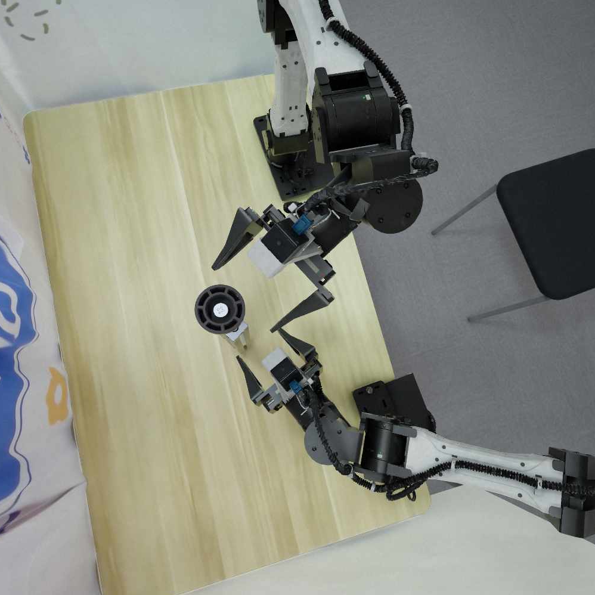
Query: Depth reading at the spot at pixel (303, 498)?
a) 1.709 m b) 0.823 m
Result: b) 0.823 m
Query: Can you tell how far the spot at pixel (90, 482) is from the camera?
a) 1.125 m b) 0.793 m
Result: b) 0.793 m
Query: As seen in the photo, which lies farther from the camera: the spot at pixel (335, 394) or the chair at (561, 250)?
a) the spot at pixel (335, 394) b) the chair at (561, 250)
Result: b) the chair at (561, 250)
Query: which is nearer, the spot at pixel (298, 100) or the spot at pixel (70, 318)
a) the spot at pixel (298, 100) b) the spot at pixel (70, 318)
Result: a) the spot at pixel (298, 100)
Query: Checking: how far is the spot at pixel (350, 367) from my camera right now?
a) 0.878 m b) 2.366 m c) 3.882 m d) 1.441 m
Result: a) 0.878 m
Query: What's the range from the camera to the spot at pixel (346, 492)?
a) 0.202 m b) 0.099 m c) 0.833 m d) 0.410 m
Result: c) 0.833 m
